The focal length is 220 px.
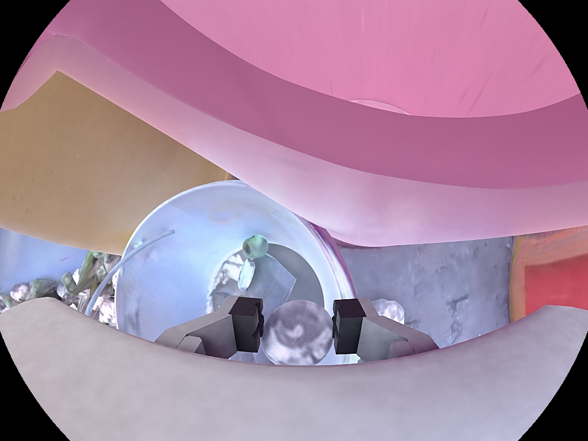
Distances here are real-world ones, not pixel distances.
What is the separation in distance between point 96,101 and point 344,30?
25.9cm

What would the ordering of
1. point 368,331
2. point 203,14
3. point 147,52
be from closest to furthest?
point 147,52 → point 368,331 → point 203,14

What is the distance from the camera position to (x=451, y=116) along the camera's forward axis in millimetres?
194

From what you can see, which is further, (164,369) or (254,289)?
(254,289)

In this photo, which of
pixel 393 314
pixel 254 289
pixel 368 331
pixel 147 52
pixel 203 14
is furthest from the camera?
pixel 254 289

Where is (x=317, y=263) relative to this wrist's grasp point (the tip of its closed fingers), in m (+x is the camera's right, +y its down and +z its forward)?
(0.017, -0.006, 0.080)

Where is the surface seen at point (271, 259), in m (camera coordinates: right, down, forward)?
(-0.022, 0.039, 0.213)

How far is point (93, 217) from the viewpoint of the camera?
0.399 feet

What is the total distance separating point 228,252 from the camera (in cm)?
24.3

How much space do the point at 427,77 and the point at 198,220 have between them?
0.304m

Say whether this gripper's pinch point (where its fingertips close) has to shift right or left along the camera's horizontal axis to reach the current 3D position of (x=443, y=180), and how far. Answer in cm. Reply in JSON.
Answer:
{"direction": "right", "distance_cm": 1.7}

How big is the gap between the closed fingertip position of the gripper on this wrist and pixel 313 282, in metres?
0.146

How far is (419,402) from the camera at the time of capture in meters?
0.022

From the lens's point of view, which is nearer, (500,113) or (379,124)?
(379,124)

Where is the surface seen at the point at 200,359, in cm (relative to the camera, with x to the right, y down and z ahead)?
(-1.9, 2.9, 3.6)

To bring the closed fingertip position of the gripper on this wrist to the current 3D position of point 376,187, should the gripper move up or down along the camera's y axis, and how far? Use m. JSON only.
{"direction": "up", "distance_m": 0.043}

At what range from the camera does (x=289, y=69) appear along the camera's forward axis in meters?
0.211

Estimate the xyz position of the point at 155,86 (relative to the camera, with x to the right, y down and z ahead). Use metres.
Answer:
(-0.019, -0.019, 0.022)

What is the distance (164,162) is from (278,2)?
197mm

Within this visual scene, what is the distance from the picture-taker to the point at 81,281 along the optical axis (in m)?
0.201

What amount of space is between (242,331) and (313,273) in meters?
0.169

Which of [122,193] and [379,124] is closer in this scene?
[379,124]

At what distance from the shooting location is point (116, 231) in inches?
6.01

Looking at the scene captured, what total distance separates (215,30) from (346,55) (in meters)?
0.171

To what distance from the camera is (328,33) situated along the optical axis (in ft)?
0.607

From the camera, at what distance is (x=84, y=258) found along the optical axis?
29.2 centimetres

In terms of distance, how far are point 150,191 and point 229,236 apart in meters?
0.091
